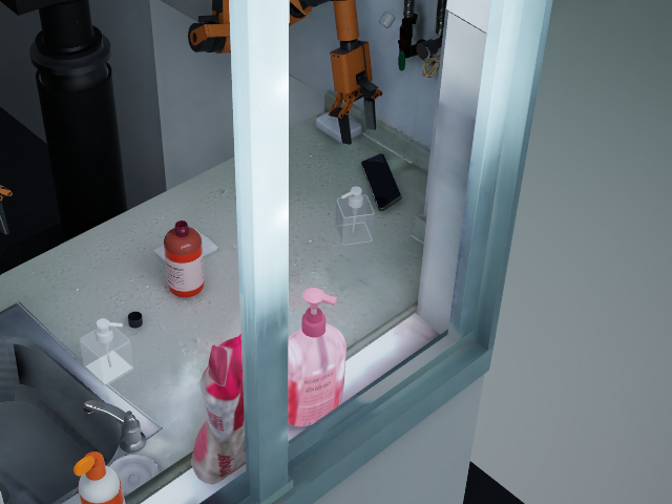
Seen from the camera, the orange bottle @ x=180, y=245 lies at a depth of 6.7 ft.
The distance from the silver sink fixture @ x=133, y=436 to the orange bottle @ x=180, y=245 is 1.2 ft.
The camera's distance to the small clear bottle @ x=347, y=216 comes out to 7.2 ft.
